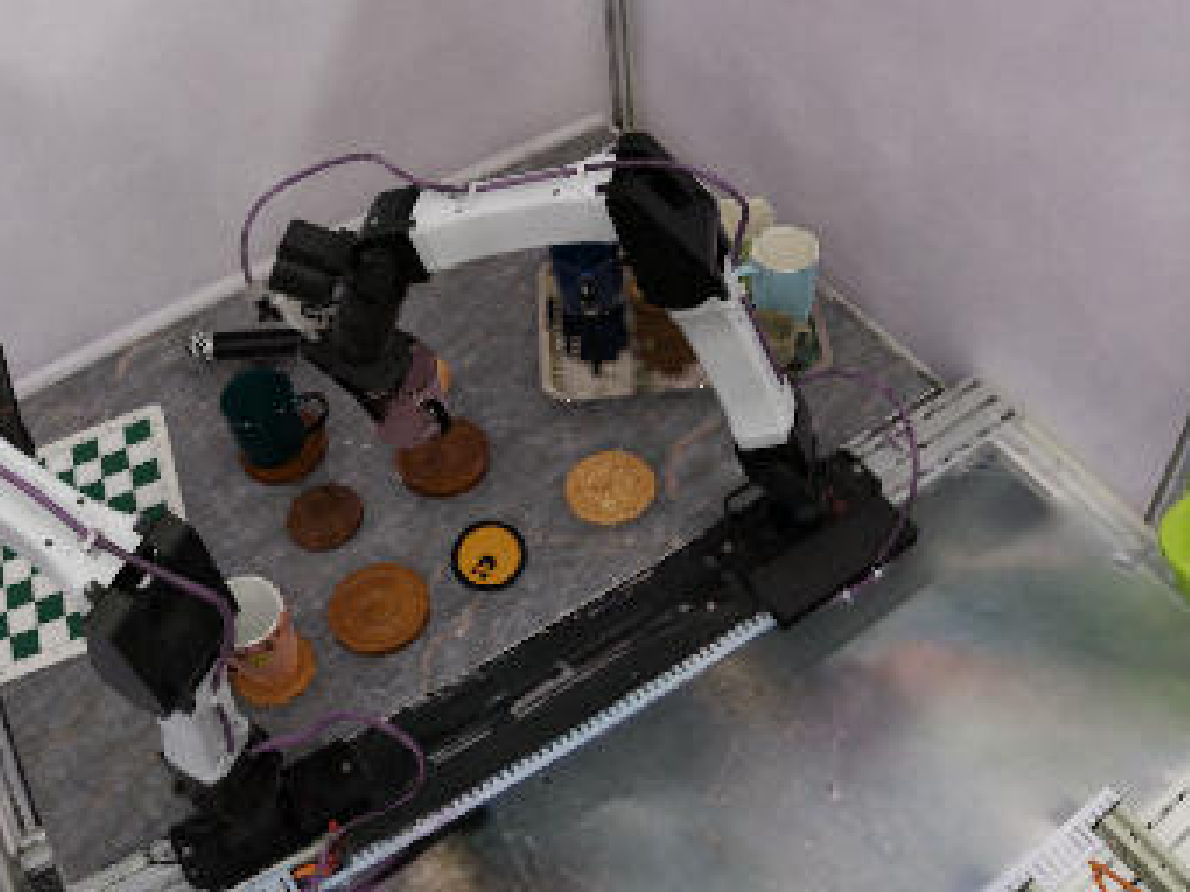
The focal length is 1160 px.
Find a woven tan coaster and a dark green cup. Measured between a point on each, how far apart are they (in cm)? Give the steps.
Woven tan coaster: at (610, 498), depth ≈ 125.2 cm
Dark green cup: at (271, 435), depth ≈ 125.6 cm
Gap across the image ≈ 38.7 cm
Depth gap = 125.6 - 125.2 = 0.4 cm
Total distance = √(gap across the image² + depth gap²) = √(38.7² + 0.4²) = 38.7 cm
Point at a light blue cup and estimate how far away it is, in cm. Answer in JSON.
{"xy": [785, 288], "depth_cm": 135.0}
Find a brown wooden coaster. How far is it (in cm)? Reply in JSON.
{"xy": [362, 613], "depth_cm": 116.3}
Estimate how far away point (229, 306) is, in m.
1.522
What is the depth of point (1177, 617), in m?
1.098
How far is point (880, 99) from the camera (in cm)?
128.0
